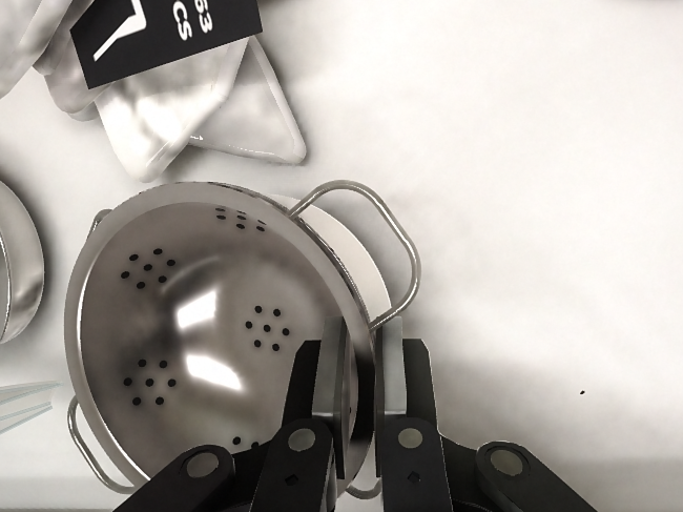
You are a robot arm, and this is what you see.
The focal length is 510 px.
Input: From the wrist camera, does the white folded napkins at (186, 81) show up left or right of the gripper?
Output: left
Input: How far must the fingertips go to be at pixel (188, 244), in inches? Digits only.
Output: 2.5
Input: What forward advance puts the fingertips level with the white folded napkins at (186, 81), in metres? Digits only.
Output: 0.060
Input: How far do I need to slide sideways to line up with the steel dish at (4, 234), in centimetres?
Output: 15.3 left
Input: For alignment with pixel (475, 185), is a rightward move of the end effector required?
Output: Yes
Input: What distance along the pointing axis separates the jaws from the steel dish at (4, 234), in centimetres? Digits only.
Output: 7.4
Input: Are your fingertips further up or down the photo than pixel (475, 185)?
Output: Down
